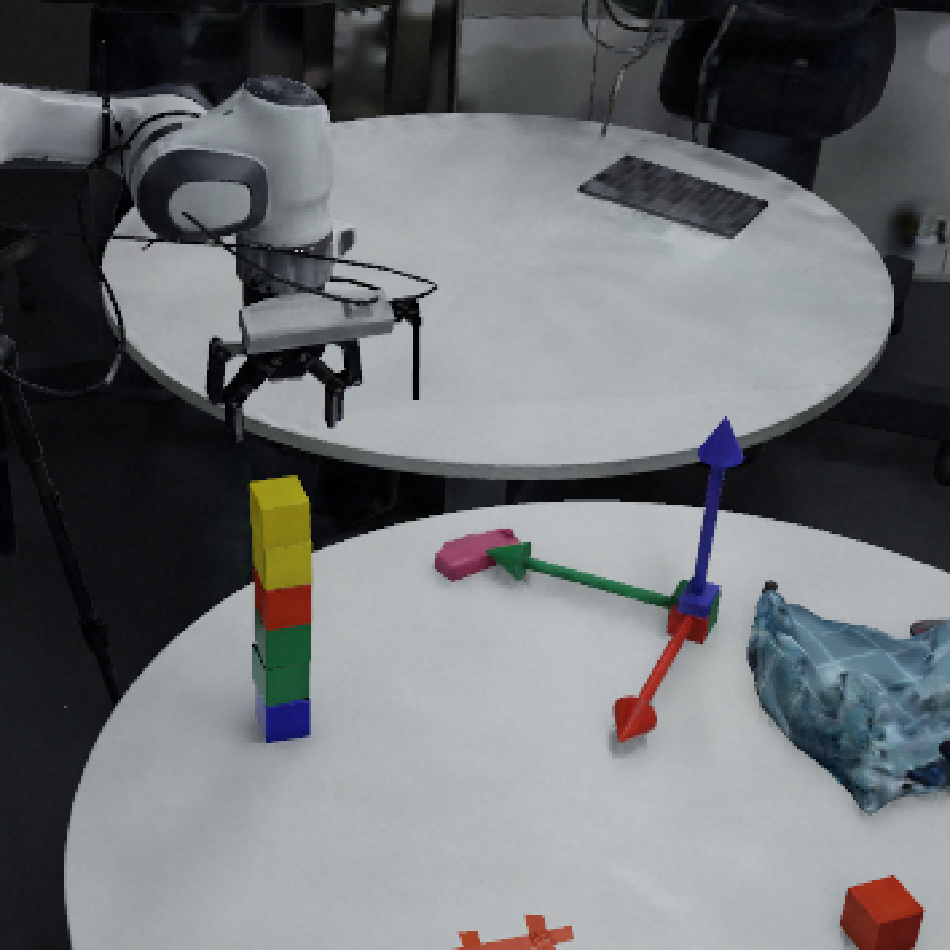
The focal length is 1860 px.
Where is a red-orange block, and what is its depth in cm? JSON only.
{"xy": [884, 916], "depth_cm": 168.0}
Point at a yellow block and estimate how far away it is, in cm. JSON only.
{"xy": [272, 564], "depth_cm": 183.9}
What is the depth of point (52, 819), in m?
2.941
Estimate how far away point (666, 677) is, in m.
2.046
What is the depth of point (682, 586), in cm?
210.8
